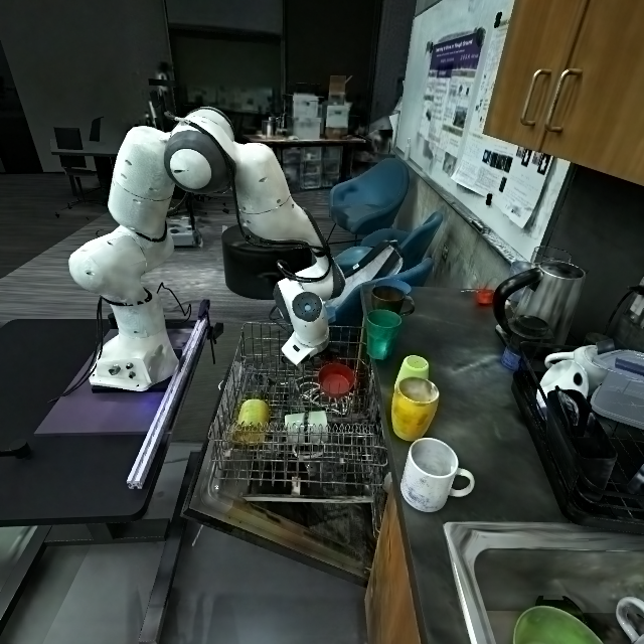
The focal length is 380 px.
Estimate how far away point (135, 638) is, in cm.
118.1
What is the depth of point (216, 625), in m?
1.219
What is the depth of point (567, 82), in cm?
75.7
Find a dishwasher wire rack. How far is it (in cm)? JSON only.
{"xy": [361, 416], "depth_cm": 118.0}
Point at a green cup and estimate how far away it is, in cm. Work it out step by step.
Position in the image: (387, 322)
Edges: (383, 309), (383, 359)
Size in the image = 359 - 309 = 50 px
Actual size ~ 13.1 cm
Depth = focal length * actual size / size in the image = 380 * 13.1 / 50 = 99.6 cm
